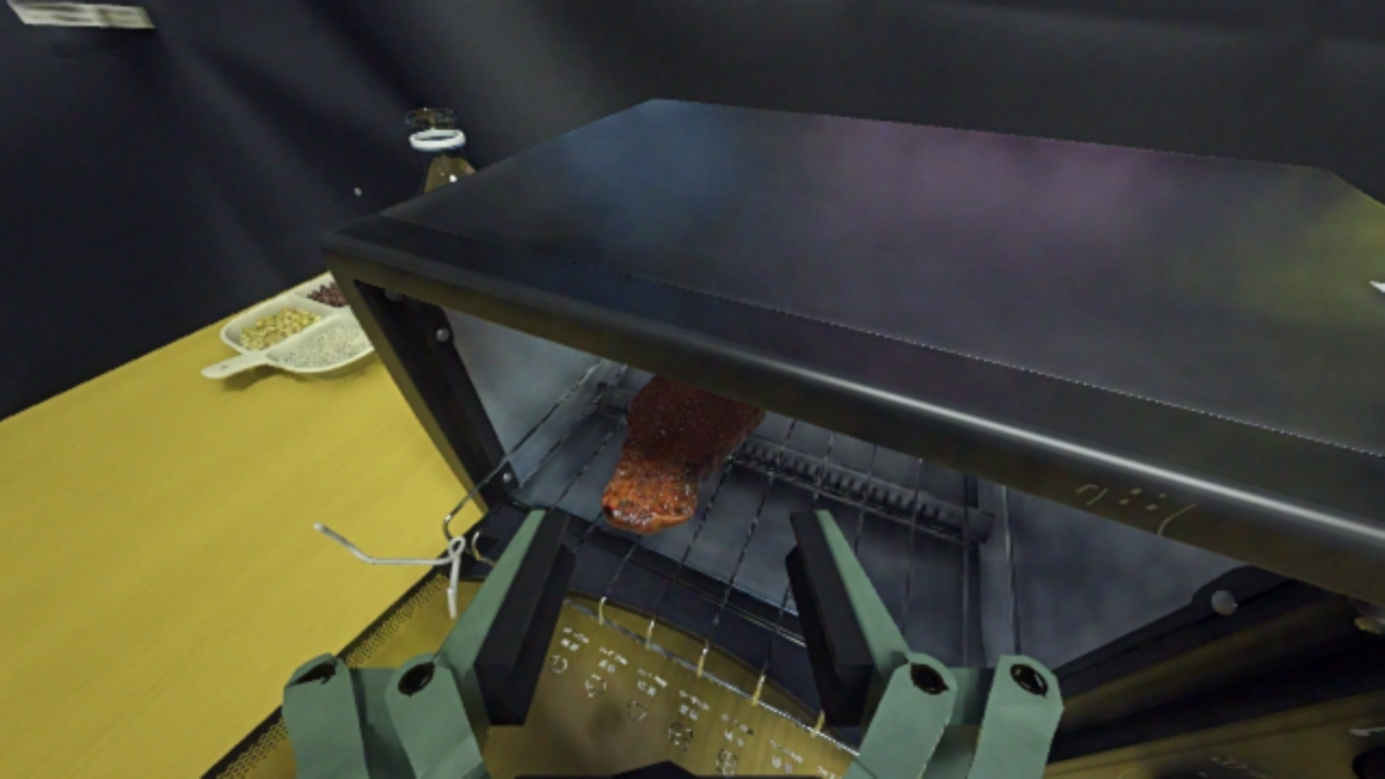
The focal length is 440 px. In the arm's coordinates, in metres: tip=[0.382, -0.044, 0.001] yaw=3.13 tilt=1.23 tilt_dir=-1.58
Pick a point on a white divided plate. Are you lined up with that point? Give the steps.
White divided plate: at (347, 366)
Going straight down, the gripper lands at: (682, 608)
Offset right in the picture ≈ -0.288 m
Offset up in the picture ≈ 0.203 m
Picture right, in the arm's axes = (cos(yaw), sin(yaw)) = (cos(3.13), sin(3.13)) = (-1.000, 0.012)
Picture up, in the arm's axes = (-sin(yaw), cos(yaw)) = (-0.012, -1.000)
Move = offset right × picture right + offset up × picture up = -0.288 × (-1.000, 0.012) + 0.203 × (-0.012, -1.000) = (0.286, -0.206) m
Goal = tip + move = (0.382, -0.044) + (0.286, -0.206) = (0.668, -0.250) m
Distance to move = √(0.286² + (-0.206)²) = 0.352 m
Lined up (within 0.02 m)? 0.352 ≥ 0.02, so no
